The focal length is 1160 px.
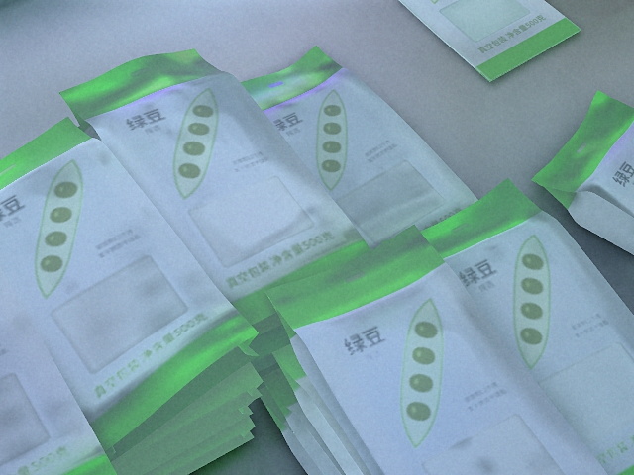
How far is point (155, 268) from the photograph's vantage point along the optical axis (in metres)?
0.835

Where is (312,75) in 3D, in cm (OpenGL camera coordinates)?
(-0.4, 15.8, -112.5)

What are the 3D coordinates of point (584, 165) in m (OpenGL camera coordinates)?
(0.248, 0.067, -1.070)

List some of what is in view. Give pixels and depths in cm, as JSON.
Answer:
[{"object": "finished pack", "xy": [385, 336], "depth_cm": 82.5}]

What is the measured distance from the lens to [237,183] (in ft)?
2.945

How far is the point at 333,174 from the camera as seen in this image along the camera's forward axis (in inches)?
40.77

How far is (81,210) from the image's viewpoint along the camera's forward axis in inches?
33.83

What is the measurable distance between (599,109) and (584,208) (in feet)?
0.388

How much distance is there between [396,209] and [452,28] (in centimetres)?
27.7

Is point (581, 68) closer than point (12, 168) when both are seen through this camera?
No

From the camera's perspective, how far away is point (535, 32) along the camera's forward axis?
1209 mm

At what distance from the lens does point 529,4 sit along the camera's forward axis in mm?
1234

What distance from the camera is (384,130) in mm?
1067

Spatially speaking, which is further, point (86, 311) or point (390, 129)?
point (390, 129)

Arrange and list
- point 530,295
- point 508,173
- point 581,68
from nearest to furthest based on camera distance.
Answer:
1. point 530,295
2. point 508,173
3. point 581,68

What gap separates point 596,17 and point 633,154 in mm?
234

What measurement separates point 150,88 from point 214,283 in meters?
0.203

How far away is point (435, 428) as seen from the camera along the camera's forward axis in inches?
31.01
